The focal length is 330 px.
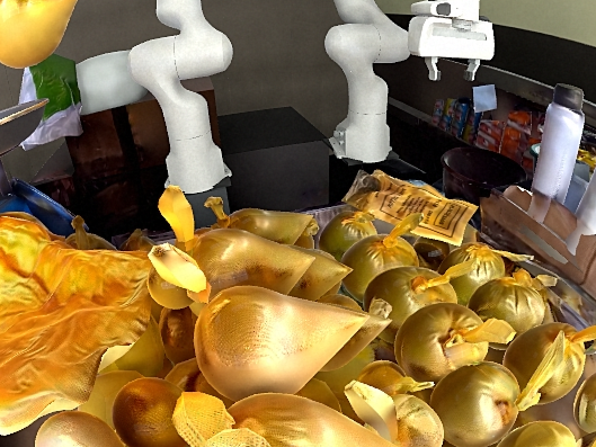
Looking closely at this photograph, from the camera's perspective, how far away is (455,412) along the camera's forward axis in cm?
34.1

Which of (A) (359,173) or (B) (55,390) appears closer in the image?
(B) (55,390)

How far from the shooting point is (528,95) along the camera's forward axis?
81.7 centimetres

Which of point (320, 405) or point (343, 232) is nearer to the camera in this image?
point (320, 405)

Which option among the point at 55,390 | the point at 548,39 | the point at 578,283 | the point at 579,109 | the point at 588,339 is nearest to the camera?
the point at 55,390

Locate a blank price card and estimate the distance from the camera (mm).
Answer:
(486, 100), 974 mm

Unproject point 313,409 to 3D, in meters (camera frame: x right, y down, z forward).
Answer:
(0.009, 0.125, 0.199)

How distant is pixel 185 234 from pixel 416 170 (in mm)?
1286

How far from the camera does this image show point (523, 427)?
0.287 metres

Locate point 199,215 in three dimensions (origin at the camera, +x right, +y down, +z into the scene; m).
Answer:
(-0.260, -0.020, 0.856)

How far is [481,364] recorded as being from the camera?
377mm

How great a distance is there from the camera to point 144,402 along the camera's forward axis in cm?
23.1

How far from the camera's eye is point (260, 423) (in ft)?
0.602

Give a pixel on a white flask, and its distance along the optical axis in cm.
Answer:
(565, 123), 38.6 cm

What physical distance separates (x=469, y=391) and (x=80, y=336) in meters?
0.445

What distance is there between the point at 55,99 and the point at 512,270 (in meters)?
1.381

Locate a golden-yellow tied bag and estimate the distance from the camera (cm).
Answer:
(34,10), 28.2 cm

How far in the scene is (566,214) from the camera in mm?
427

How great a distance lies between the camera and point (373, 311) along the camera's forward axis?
0.440 m

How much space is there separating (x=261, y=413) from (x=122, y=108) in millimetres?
1259
